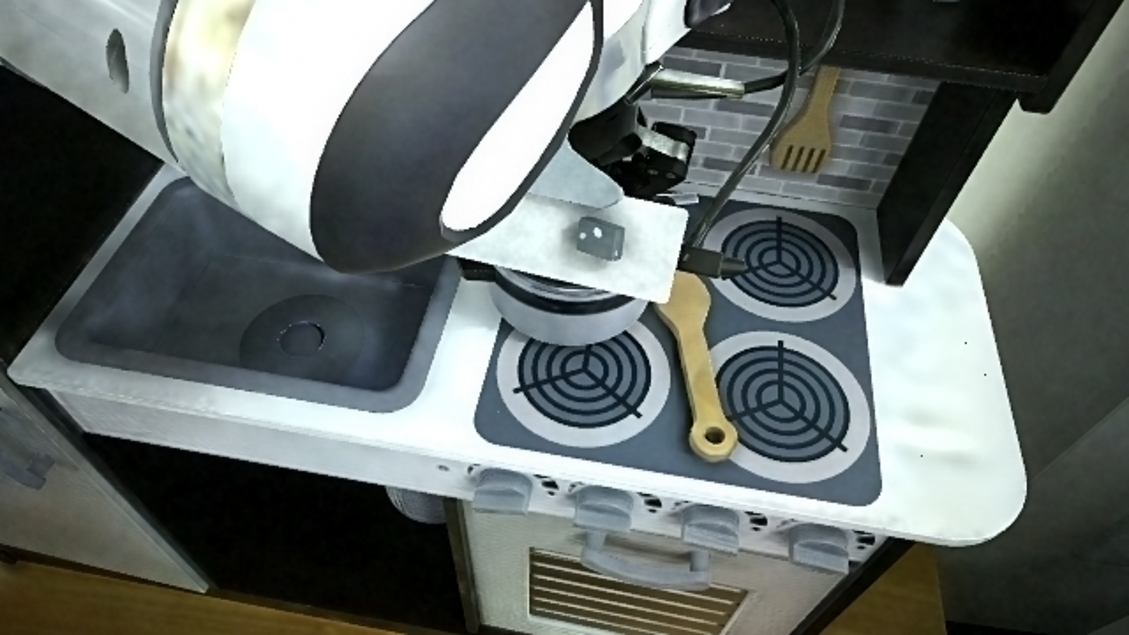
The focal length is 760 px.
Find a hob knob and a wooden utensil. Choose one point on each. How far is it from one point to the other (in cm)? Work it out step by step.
Hob knob: pixel (815, 540), depth ≈ 48.5 cm
Wooden utensil: pixel (701, 376), depth ≈ 50.0 cm
Offset across the image ≈ 12.6 cm
Depth offset = 50.0 − 48.5 = 1.5 cm
Distance = √(offset across the image² + depth offset²) = √(12.6² + 1.5²) = 12.7 cm
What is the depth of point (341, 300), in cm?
62.9
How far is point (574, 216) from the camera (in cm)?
29.7
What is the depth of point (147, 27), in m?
0.168
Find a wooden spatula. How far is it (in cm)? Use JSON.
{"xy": [812, 147], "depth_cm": 57.6}
